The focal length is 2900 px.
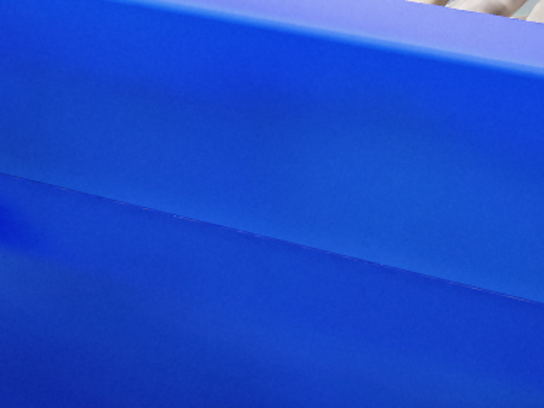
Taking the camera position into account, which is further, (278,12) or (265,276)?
(265,276)

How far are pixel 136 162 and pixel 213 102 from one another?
0.022 metres

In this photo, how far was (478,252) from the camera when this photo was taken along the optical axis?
42.4 centimetres

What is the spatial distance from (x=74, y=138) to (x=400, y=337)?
0.064 metres

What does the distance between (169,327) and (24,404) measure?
1.77 inches

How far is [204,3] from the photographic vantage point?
0.448 m

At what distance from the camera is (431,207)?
427 mm

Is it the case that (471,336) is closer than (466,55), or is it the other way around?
(466,55)

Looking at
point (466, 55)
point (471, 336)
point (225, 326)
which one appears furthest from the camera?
point (225, 326)

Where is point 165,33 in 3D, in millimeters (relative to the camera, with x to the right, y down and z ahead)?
(-17, -27, 452)

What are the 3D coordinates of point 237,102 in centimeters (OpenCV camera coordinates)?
(-0.5, -1.6, 44.7)

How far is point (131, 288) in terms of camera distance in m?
0.496

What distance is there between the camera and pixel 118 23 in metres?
0.459

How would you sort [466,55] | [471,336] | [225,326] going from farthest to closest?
[225,326]
[471,336]
[466,55]

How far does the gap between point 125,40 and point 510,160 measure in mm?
75

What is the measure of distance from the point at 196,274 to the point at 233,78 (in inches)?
1.95

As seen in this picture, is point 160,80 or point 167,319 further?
point 167,319

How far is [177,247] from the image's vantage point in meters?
0.484

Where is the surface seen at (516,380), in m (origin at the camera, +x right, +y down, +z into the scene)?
(0.037, 0.027, 0.444)

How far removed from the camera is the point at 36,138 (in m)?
0.480

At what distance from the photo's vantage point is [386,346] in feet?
1.509

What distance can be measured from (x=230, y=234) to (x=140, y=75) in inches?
1.30

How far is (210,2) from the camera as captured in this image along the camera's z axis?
44.9cm
